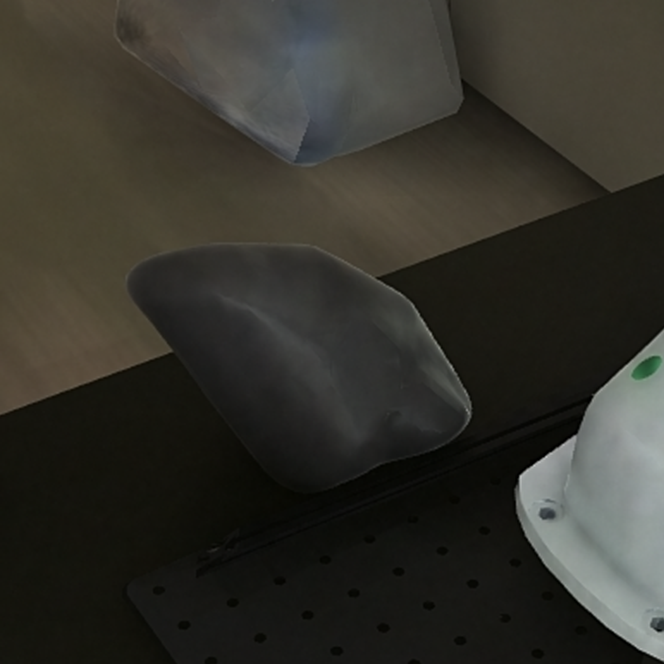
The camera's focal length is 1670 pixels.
Prompt: So is the spot at pixel x=441, y=18 further from the camera than 400 cm, would you say?
[A] Yes
[B] No
Response: [B]

Prompt: Estimate the extra distance from the camera to the spot at pixel x=633, y=90 compared with the spot at pixel x=276, y=573.
[A] 140.3 cm
[B] 216.6 cm
Response: [A]

Prompt: Give me the range from the camera to the spot at pixel x=325, y=42.
[A] 83.0 cm
[B] 140.9 cm
[C] 239.2 cm
[D] 48.9 cm
Response: [C]

Prompt: Work out how far the spot at pixel x=602, y=351 is from the camera's viewpoint.
[A] 188.2 cm
[B] 47.0 cm
[C] 376.4 cm
[D] 94.1 cm
Response: [D]

